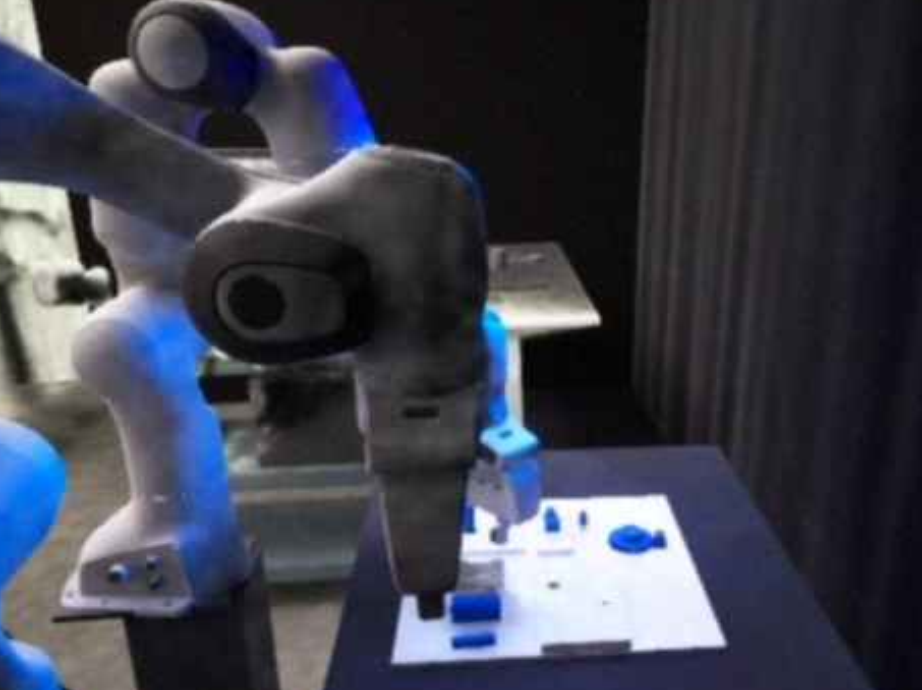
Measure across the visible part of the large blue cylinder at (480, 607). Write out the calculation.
Real span ≈ 5.9 cm
Edge pixels: (450, 609), (500, 607)
Span in pixels = √((500 - 450)² + (609 - 607)²) = 50 px
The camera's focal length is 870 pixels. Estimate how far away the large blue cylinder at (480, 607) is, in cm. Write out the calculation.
Depth = focal length × real span / span in pixels = 870 × 5.9 / 50 = 102.7 cm
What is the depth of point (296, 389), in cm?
216.2
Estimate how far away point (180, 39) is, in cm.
82.1
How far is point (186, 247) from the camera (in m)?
0.979
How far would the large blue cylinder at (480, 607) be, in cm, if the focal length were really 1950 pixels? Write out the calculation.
Depth = focal length × real span / span in pixels = 1950 × 5.9 / 50 = 230.1 cm
